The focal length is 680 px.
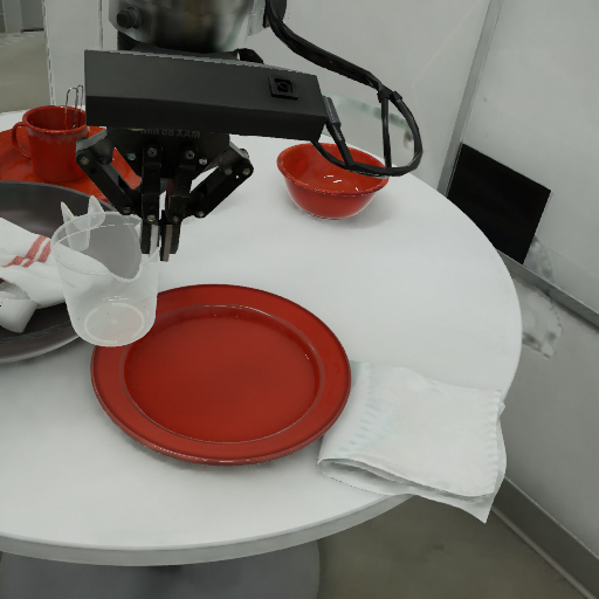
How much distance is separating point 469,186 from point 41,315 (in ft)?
2.87

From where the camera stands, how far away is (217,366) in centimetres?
69.8

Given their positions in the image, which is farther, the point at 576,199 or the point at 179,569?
the point at 179,569

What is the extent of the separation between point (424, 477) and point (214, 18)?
0.42m

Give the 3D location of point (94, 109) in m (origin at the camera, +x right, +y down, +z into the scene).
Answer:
(-0.107, -0.099, 0.352)

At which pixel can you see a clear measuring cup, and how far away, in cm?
(89, 275), 49.3 cm

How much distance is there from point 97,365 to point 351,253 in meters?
0.40

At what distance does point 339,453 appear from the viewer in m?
0.60

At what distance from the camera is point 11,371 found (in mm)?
663

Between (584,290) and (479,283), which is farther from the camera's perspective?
(584,290)

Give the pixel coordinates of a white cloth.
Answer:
(399, 433)

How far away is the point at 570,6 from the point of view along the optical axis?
106.1 cm

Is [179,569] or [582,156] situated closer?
[582,156]

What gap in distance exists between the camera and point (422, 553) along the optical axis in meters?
1.41

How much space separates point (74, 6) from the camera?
2.01 m

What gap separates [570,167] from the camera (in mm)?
1139

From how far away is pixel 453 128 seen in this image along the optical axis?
1319 millimetres

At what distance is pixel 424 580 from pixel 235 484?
0.92 metres

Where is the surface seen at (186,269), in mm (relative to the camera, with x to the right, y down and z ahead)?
(-140, -37, 839)
